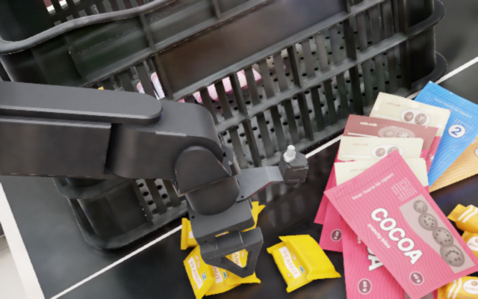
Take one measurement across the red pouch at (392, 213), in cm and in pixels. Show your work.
Actual span ≈ 15.3 cm
Edge pixels: (361, 172), (444, 284)
Apparent span = √((444 - 361)² + (284 - 172)²) = 139 px
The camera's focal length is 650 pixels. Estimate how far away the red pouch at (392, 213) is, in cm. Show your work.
Depth = focal length × actual span / apparent span = 650 × 15.3 / 139 = 71.5 cm
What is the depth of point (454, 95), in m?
0.850
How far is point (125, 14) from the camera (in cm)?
68.4
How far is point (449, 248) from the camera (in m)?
0.705
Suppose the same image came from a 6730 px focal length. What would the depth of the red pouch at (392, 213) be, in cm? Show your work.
Depth = focal length × actual span / apparent span = 6730 × 15.3 / 139 = 740.8 cm
